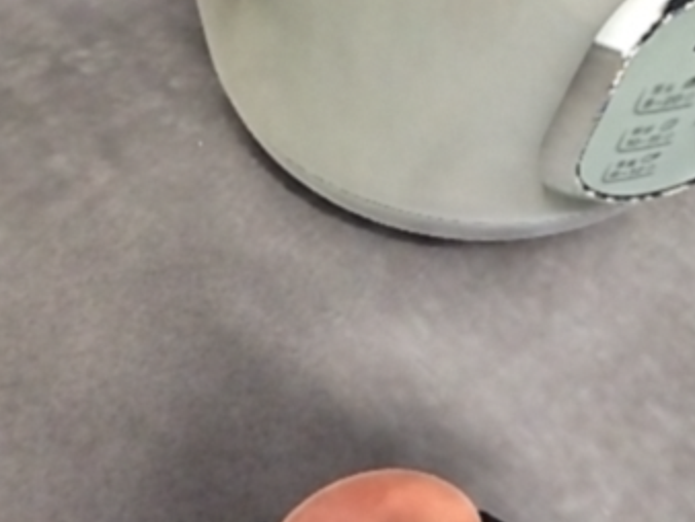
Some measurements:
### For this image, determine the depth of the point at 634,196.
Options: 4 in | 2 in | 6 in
6 in

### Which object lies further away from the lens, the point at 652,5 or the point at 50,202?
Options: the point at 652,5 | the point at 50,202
the point at 50,202

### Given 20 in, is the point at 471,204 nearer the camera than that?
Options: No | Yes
Yes

